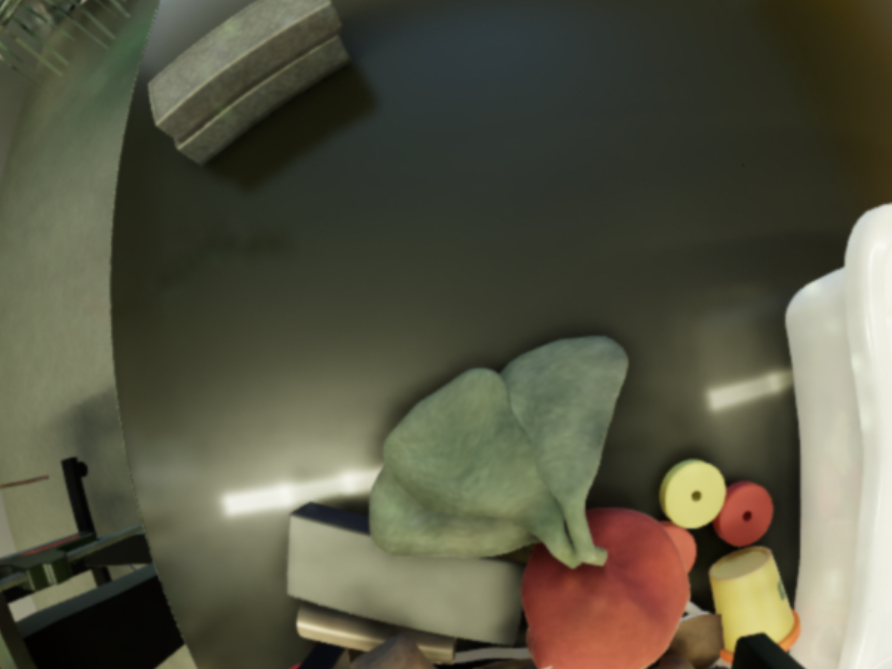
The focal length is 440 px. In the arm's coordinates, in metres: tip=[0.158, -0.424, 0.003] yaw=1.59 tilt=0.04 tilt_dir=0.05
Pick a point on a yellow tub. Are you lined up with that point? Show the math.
Yellow tub: at (740, 583)
Spot straight below the gripper: (527, 536)
Error right in the picture ≈ 0.111 m
Error up in the picture ≈ -0.036 m
Picture right, in the arm's axes = (cos(yaw), sin(yaw)) = (cos(1.59), sin(1.59)) = (-0.019, 1.000)
Picture up, in the arm's axes = (-sin(yaw), cos(yaw)) = (-1.000, -0.019)
Move = error right * picture right + error up * picture up = 0.111 * (-0.019, 1.000) + (-0.036) * (-1.000, -0.019) = (0.034, 0.112) m
Goal = tip + move = (0.158, -0.424) + (0.034, 0.112) = (0.192, -0.312) m
Length of the move = sqrt(0.034^2 + 0.112^2) = 0.117 m
Lined up (within 0.02 m)? 0.117 >= 0.02, so no
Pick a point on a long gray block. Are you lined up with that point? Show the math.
Long gray block: at (286, 77)
Spot straight below the gripper: (527, 536)
Error right in the picture ≈ -0.148 m
Error up in the picture ≈ 0.259 m
Picture right, in the arm's axes = (cos(yaw), sin(yaw)) = (cos(1.59), sin(1.59)) = (-0.019, 1.000)
Picture up, in the arm's axes = (-sin(yaw), cos(yaw)) = (-1.000, -0.019)
Move = error right * picture right + error up * picture up = -0.148 * (-0.019, 1.000) + 0.259 * (-1.000, -0.019) = (-0.256, -0.153) m
Goal = tip + move = (0.158, -0.424) + (-0.256, -0.153) = (-0.098, -0.577) m
Length of the move = sqrt((-0.256)^2 + (-0.153)^2) = 0.298 m
Lined up (within 0.02 m)? 0.298 >= 0.02, so no
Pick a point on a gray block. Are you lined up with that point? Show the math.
Gray block: at (282, 14)
Spot straight below the gripper: (527, 536)
Error right in the picture ≈ -0.141 m
Error up in the picture ≈ 0.282 m
Picture right, in the arm's axes = (cos(yaw), sin(yaw)) = (cos(1.59), sin(1.59)) = (-0.019, 1.000)
Picture up, in the arm's axes = (-sin(yaw), cos(yaw)) = (-1.000, -0.019)
Move = error right * picture right + error up * picture up = -0.141 * (-0.019, 1.000) + 0.282 * (-1.000, -0.019) = (-0.279, -0.146) m
Goal = tip + move = (0.158, -0.424) + (-0.279, -0.146) = (-0.121, -0.570) m
Length of the move = sqrt((-0.279)^2 + (-0.146)^2) = 0.315 m
Lined up (within 0.02 m)? 0.315 >= 0.02, so no
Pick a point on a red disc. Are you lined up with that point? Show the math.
Red disc: at (746, 518)
Spot straight below the gripper: (527, 536)
Error right in the picture ≈ 0.127 m
Error up in the picture ≈ -0.009 m (measured in the arm's xy plane; from this camera angle, the point appears above the landing spot)
Picture right, in the arm's axes = (cos(yaw), sin(yaw)) = (cos(1.59), sin(1.59)) = (-0.019, 1.000)
Picture up, in the arm's axes = (-sin(yaw), cos(yaw)) = (-1.000, -0.019)
Move = error right * picture right + error up * picture up = 0.127 * (-0.019, 1.000) + (-0.009) * (-1.000, -0.019) = (0.007, 0.127) m
Goal = tip + move = (0.158, -0.424) + (0.007, 0.127) = (0.165, -0.297) m
Length of the move = sqrt(0.007^2 + 0.127^2) = 0.127 m
Lined up (within 0.02 m)? 0.127 >= 0.02, so no
